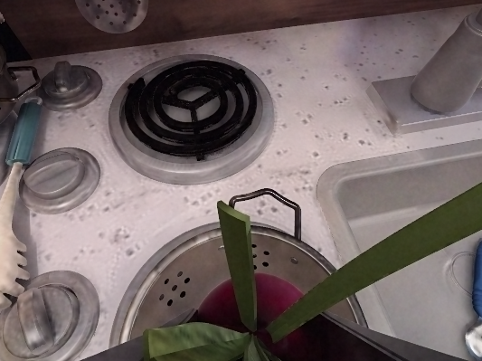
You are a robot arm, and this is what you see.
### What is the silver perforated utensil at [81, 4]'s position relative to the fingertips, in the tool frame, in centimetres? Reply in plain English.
Approximately 10.9 cm to the left, 10.7 cm up and 15.9 cm forward.

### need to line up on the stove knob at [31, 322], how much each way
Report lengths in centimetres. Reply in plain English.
10.8 cm to the left and 3.5 cm down, then it's aligned.

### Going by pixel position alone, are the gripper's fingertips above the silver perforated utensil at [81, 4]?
No.

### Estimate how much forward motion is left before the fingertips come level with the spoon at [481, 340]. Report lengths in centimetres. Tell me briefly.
6.6 cm.

